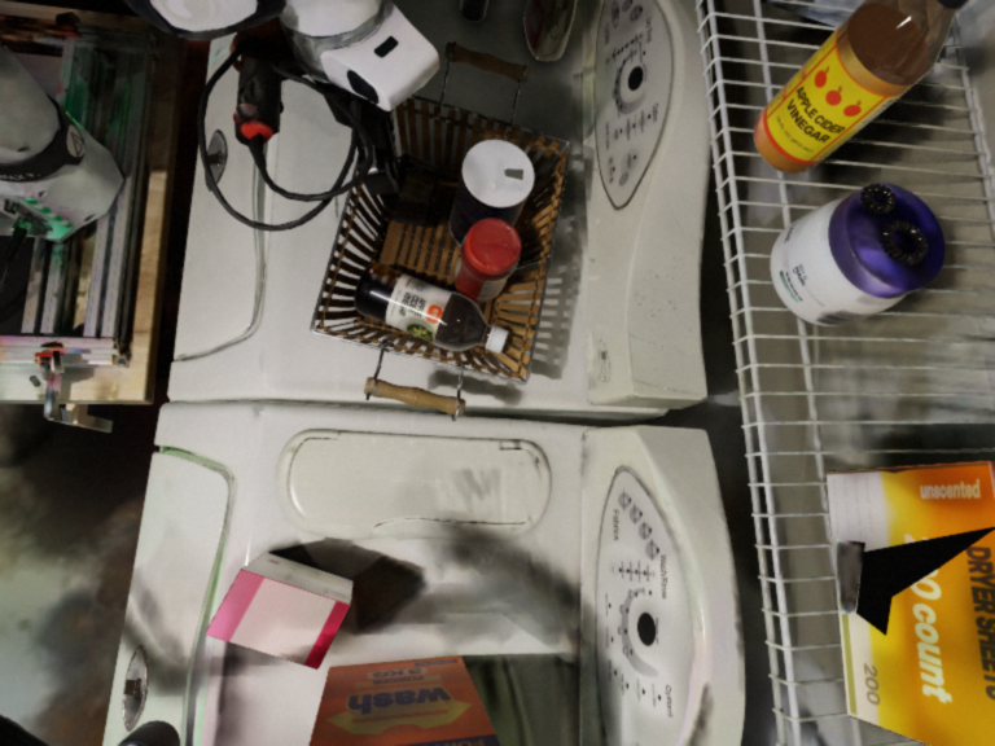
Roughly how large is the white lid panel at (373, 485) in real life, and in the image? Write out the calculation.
True size ≈ 33.5 cm
Endpoints: (276, 480), (550, 495)
Size in pixels = √((550 - 276)² + (495 - 480)²) = 274 px
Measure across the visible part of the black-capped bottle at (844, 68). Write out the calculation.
True size ≈ 6.9 cm
Endpoints: (821, 45), (884, 108)
Size in pixels = √((884 - 821)² + (108 - 45)²) = 89 px
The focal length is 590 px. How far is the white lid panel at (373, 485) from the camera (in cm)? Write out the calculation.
Depth = focal length · true size / size in pixels = 590 · 33.5 / 274 = 72.1 cm
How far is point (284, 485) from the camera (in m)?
0.70
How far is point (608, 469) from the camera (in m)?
0.74
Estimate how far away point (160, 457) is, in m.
0.75
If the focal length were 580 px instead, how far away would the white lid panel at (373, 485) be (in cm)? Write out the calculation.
Depth = focal length · true size / size in pixels = 580 · 33.5 / 274 = 70.9 cm
